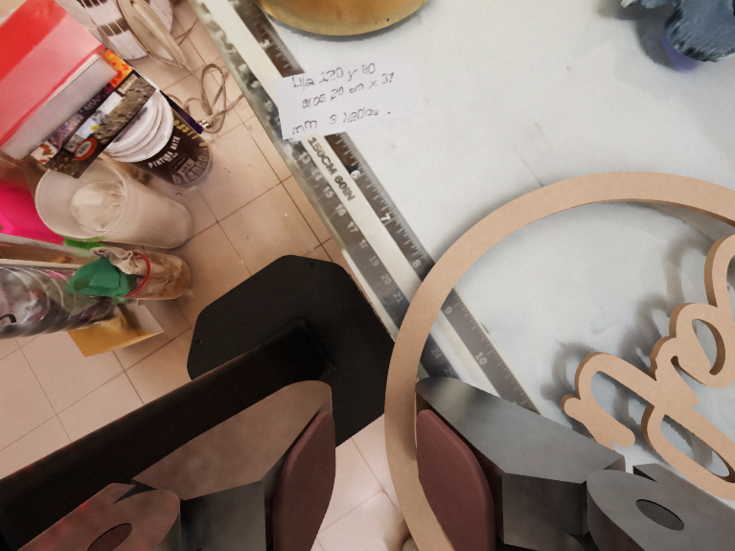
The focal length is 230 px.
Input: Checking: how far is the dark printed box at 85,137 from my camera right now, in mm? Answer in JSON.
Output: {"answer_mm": 603}
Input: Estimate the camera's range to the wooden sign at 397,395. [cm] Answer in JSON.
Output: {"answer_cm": 9.3}
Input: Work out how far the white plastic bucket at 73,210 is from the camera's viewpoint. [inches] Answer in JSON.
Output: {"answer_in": 27.2}
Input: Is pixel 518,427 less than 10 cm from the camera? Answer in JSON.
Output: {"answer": true}
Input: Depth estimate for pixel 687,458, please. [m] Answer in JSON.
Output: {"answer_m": 0.087}
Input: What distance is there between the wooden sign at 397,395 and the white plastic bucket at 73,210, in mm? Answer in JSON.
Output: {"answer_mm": 1099}
